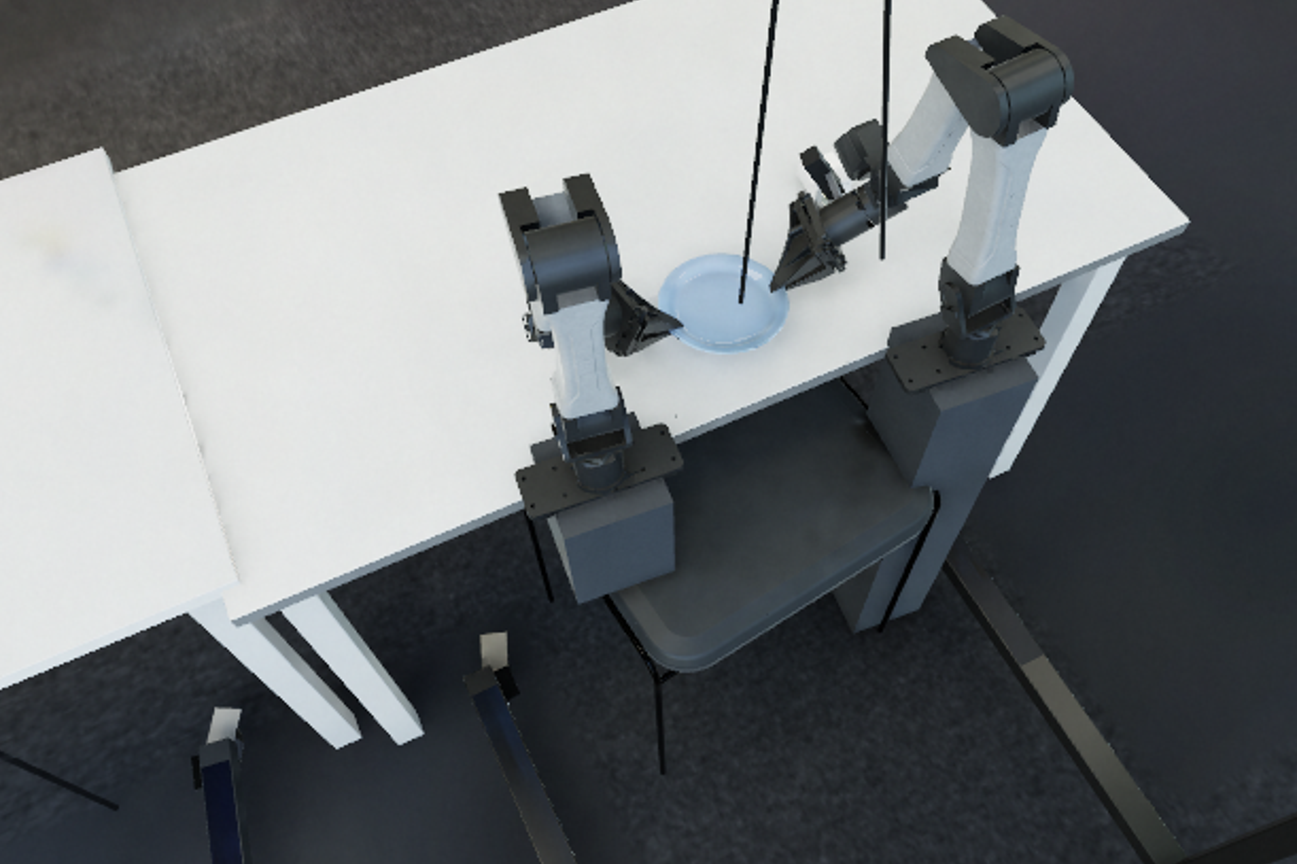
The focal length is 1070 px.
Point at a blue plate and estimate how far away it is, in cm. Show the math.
Pixel: (727, 327)
Edges: (658, 303), (789, 303)
Apparent span = 789 - 658 = 131 px
Physical span: about 17.5 cm
Distance from the camera = focal length * physical span / apparent span = 1070 * 17.5 / 131 = 142.9 cm
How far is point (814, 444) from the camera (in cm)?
155.9
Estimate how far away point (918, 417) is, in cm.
141.5
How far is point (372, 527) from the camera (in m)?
1.323
